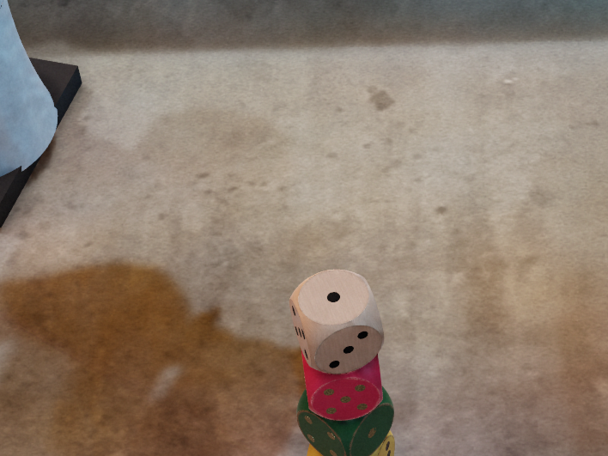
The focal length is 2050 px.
**Question:** Need the closer of pixel <413, 258> and the wooden beige die near <331, 308> to the camera. Answer in a sentence.
**Answer:** When pixel <413, 258> and the wooden beige die near <331, 308> are compared by distance to the camera, the closer is the wooden beige die near <331, 308>.

**Question:** Estimate depth: pixel <216, 368>. Answer in a sentence.
**Answer:** Relative to the camera, pixel <216, 368> sits at a depth of 1.5 metres.

**Question:** From pixel <517, 79>, how far is the wooden beige die near <331, 308>? Answer in a sentence.
**Answer:** Between pixel <517, 79> and the wooden beige die near <331, 308>, the distance is 0.5 metres.

**Question:** What's the z-distance of pixel <22, 58> from the camera? Answer in a sentence.
**Answer:** Seen from the camera, pixel <22, 58> lies at a depth of 1.6 metres.

**Question:** Tell me if pixel <556, 146> is beyond 3 metres from the camera.
**Answer:** No

**Question:** camera to pixel <487, 9> distance pls
Answer in a sentence.
**Answer:** Relative to the camera, pixel <487, 9> sits at a depth of 1.8 metres.

